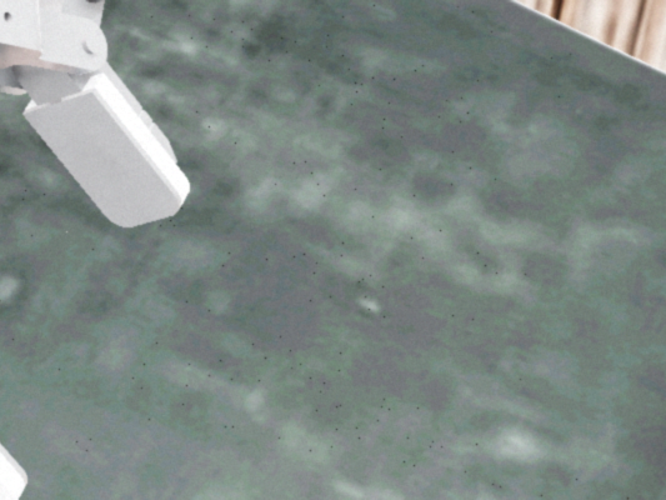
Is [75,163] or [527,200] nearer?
[75,163]

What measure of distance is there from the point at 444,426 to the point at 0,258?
160 mm

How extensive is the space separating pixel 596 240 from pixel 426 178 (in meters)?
0.063

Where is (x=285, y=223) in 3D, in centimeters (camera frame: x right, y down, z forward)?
(-1.6, -0.9, 104.5)

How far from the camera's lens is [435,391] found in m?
1.002

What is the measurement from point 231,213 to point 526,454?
13.8cm

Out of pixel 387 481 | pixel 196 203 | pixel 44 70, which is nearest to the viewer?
pixel 44 70

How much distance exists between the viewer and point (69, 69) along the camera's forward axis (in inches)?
26.69

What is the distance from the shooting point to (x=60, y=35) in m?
0.675

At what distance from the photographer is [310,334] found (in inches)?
39.90

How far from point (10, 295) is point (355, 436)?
0.412ft

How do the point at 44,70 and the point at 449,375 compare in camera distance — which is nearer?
the point at 44,70

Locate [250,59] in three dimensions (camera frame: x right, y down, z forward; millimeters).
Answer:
(-30, -68, 1096)

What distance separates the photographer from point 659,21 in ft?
5.200

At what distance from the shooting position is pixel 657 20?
62.38 inches

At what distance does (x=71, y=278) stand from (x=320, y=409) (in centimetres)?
9.7

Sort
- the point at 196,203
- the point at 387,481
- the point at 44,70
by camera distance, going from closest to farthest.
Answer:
the point at 44,70, the point at 387,481, the point at 196,203

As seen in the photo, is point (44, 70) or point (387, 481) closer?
point (44, 70)

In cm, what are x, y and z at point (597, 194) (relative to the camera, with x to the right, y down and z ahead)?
(9.3, -1.9, 106.7)

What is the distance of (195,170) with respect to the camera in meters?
1.058

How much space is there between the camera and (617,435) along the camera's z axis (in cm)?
99.6

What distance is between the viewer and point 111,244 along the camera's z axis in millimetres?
1032

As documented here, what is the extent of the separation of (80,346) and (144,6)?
0.162m
